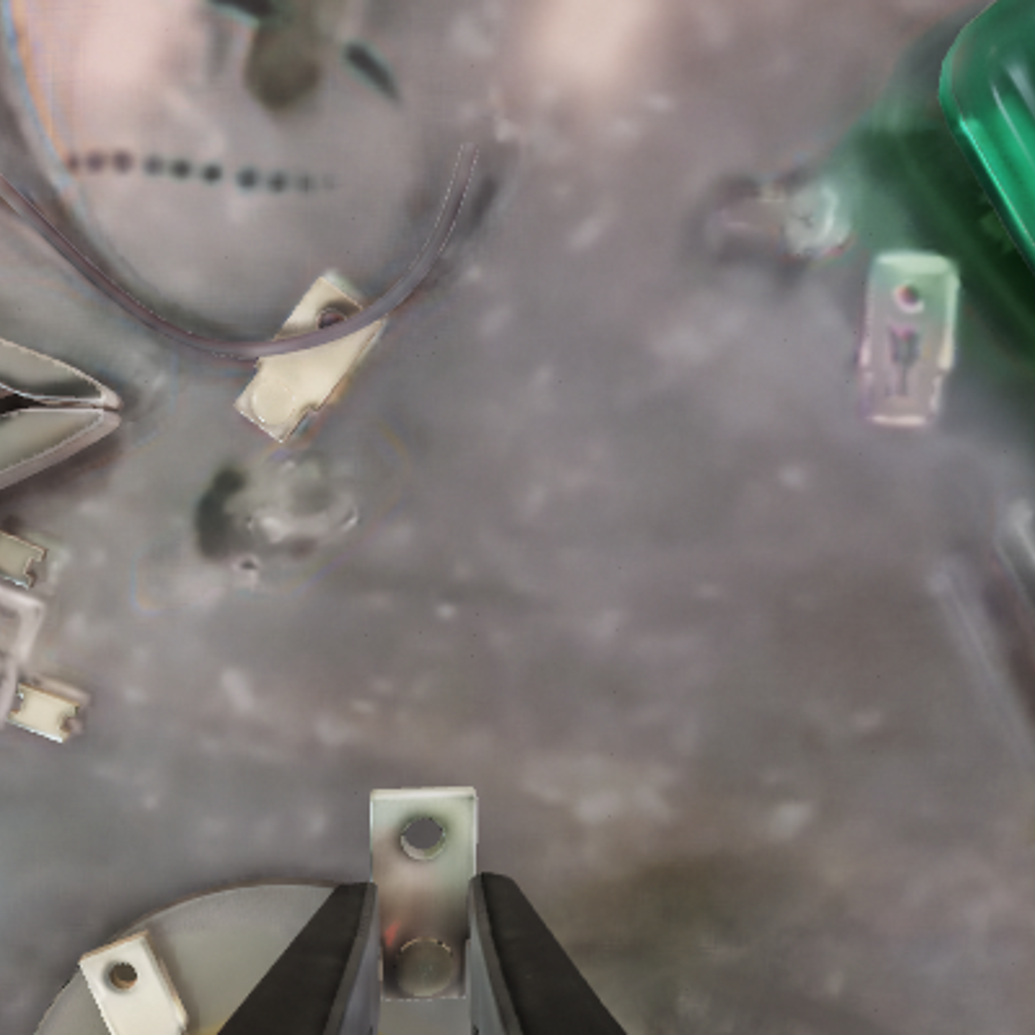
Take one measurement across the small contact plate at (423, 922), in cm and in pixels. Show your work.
True size ~ 2.5 cm
Edge pixels: (423, 789), (423, 998)
Size in pixels = 998 - 789 = 209 px
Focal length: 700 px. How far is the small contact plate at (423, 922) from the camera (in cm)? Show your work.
Distance = focal length * true size / size in pixels = 700 * 2.5 / 209 = 8.4 cm
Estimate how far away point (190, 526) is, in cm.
11.9
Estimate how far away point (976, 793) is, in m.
0.120
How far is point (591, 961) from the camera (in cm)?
12.3
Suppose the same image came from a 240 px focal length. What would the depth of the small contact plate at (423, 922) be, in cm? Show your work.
Distance = focal length * true size / size in pixels = 240 * 2.5 / 209 = 2.9 cm
